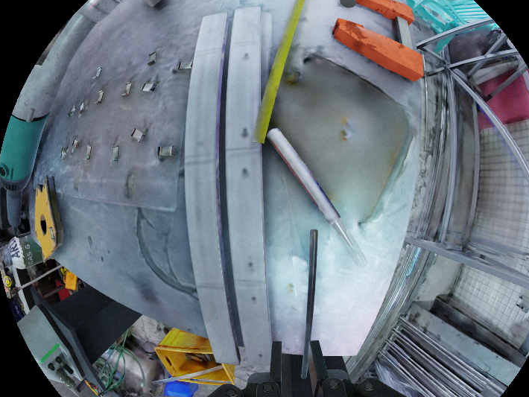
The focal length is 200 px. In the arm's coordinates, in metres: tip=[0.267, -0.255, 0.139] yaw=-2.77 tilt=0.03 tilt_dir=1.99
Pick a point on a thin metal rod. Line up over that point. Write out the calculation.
Thin metal rod: at (310, 310)
Going straight down, the gripper lands at: (292, 316)
Gap right in the image ≈ 0.015 m
Gap up in the image ≈ 0.010 m
Image right, in the arm's axes = (cos(yaw), sin(yaw)) = (cos(-2.77), sin(-2.77)) = (-0.932, -0.363)
Image up, in the arm's axes = (-sin(yaw), cos(yaw)) = (0.363, -0.932)
Move = gap right · image right + gap up · image up = 0.015 · (-0.932, -0.363) + 0.010 · (0.363, -0.932) = (-0.010, -0.015) m
Target = tip + move = (0.267, -0.255) + (-0.010, -0.015) = (0.257, -0.270) m
Length of the move = √((-0.010)² + (-0.015)²) = 0.018 m
Lined up already (within 0.02 m)? 0.018 < 0.02, so yes
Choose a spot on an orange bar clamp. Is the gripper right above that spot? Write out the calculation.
Orange bar clamp: at (359, 39)
Going straight down, the gripper lands at: (292, 316)
Gap right in the image ≈ 0.057 m
Gap up in the image ≈ 0.245 m
Image right, in the arm's axes = (cos(yaw), sin(yaw)) = (cos(-2.77), sin(-2.77)) = (-0.932, -0.363)
Image up, in the arm's axes = (-sin(yaw), cos(yaw)) = (0.363, -0.932)
Move = gap right · image right + gap up · image up = 0.057 · (-0.932, -0.363) + 0.245 · (0.363, -0.932) = (0.036, -0.249) m
Target = tip + move = (0.267, -0.255) + (0.036, -0.249) = (0.303, -0.504) m
Length of the move = √(0.036² + (-0.249)²) = 0.252 m
Lined up (within 0.02 m)? 0.252 ≥ 0.02, so no
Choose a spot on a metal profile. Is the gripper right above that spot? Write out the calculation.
Metal profile: at (210, 240)
Going straight down, the gripper lands at: (292, 316)
Gap right in the image ≈ -0.062 m
Gap up in the image ≈ 0.074 m
Image right, in the arm's axes = (cos(yaw), sin(yaw)) = (cos(-2.77), sin(-2.77)) = (-0.932, -0.363)
Image up, in the arm's axes = (-sin(yaw), cos(yaw)) = (0.363, -0.932)
Move = gap right · image right + gap up · image up = -0.062 · (-0.932, -0.363) + 0.074 · (0.363, -0.932) = (0.085, -0.046) m
Target = tip + move = (0.267, -0.255) + (0.085, -0.046) = (0.352, -0.301) m
Length of the move = √(0.085² + (-0.046)²) = 0.097 m
Lined up (within 0.02 m)? 0.097 ≥ 0.02, so no
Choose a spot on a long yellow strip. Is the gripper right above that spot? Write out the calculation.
Long yellow strip: at (282, 55)
Going straight down, the gripper lands at: (292, 316)
Gap right in the image ≈ -0.010 m
Gap up in the image ≈ 0.223 m
Image right, in the arm's axes = (cos(yaw), sin(yaw)) = (cos(-2.77), sin(-2.77)) = (-0.932, -0.363)
Image up, in the arm's axes = (-sin(yaw), cos(yaw)) = (0.363, -0.932)
Move = gap right · image right + gap up · image up = -0.010 · (-0.932, -0.363) + 0.223 · (0.363, -0.932) = (0.090, -0.204) m
Target = tip + move = (0.267, -0.255) + (0.090, -0.204) = (0.357, -0.459) m
Length of the move = √(0.090² + (-0.204)²) = 0.223 m
Lined up (within 0.02 m)? 0.223 ≥ 0.02, so no
